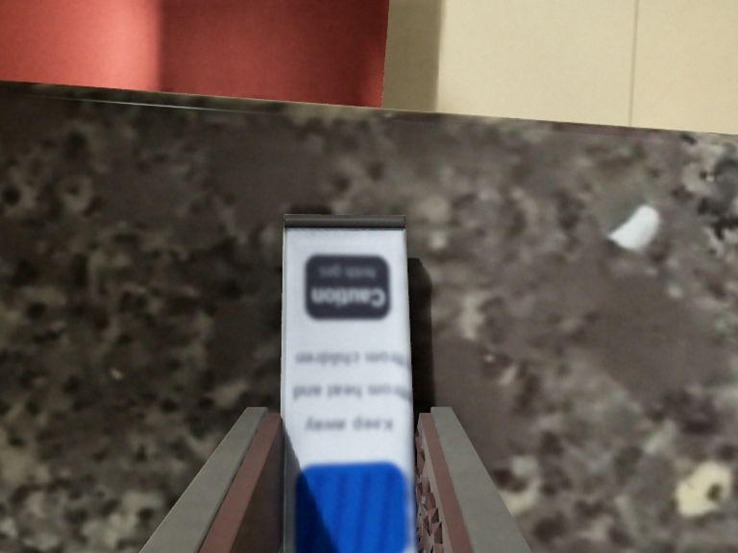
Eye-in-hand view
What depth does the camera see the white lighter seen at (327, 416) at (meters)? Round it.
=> 0.12 m
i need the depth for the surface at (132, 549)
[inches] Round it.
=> 5 in
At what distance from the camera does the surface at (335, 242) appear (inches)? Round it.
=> 5 in
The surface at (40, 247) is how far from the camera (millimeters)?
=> 142 mm
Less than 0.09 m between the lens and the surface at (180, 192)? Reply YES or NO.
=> NO
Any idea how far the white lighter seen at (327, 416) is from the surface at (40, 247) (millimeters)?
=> 66 mm
